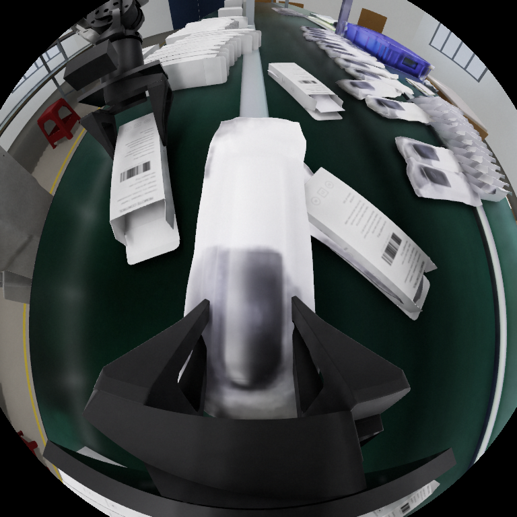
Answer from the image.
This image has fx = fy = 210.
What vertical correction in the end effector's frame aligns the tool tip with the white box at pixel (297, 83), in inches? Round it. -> up: 8
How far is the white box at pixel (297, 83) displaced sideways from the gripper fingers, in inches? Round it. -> right: 3
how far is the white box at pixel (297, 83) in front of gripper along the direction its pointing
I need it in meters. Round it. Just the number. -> 0.29
